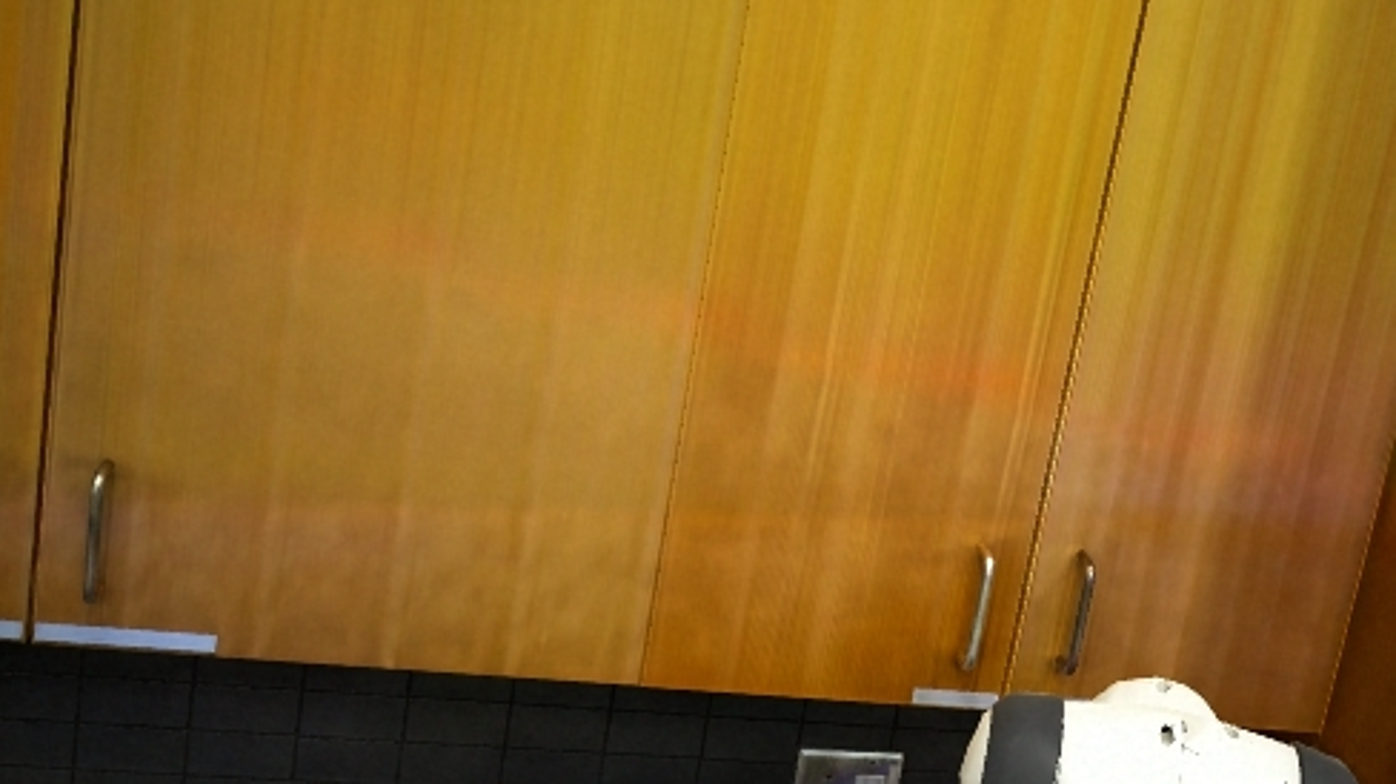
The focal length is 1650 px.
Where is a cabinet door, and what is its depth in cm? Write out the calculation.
Pixel: (873, 193)
Endpoints: (718, 191), (1092, 250)
Size in pixels = sqrt((1092 - 718)^2 + (250 - 191)^2) = 379 px
True size ≈ 30.2 cm
Depth = focal length * true size / size in pixels = 1650 * 30.2 / 379 = 131.5 cm
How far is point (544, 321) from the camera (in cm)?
124.6
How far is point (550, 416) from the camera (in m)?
1.264
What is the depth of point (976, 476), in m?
1.342
